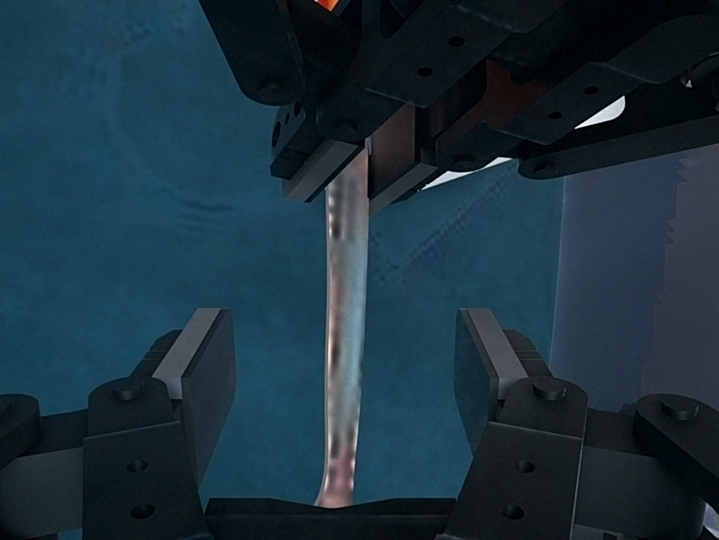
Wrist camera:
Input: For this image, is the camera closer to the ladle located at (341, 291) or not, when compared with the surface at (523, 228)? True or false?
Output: True
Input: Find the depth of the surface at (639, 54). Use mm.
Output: 103 mm or so.
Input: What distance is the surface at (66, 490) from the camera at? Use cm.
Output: It's 10 cm away.
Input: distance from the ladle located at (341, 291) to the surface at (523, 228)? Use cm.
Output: The distance is about 20 cm.
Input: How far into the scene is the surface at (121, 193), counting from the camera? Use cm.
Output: Around 26 cm.
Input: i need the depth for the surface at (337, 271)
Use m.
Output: I'd say 0.16 m.
